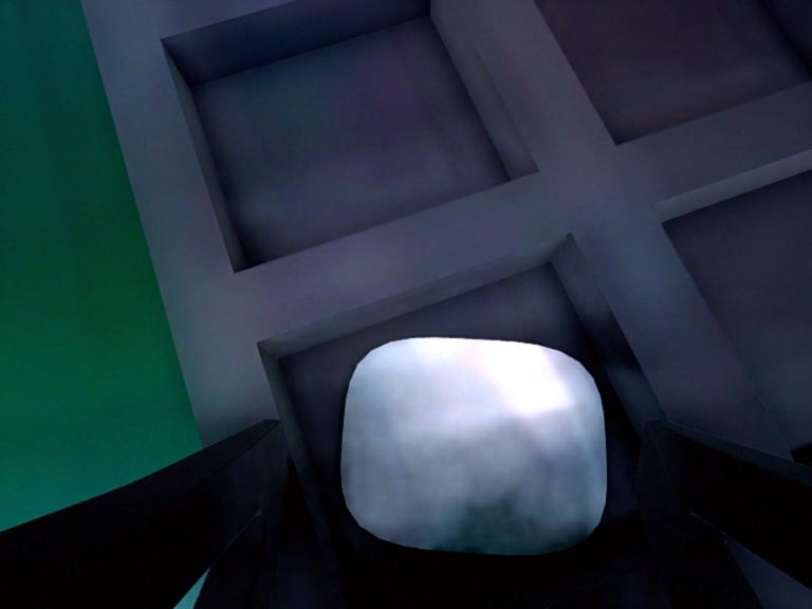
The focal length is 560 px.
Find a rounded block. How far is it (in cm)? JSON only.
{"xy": [429, 421], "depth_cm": 10.8}
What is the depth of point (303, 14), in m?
0.125
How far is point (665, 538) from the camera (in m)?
0.081
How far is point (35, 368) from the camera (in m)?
0.140
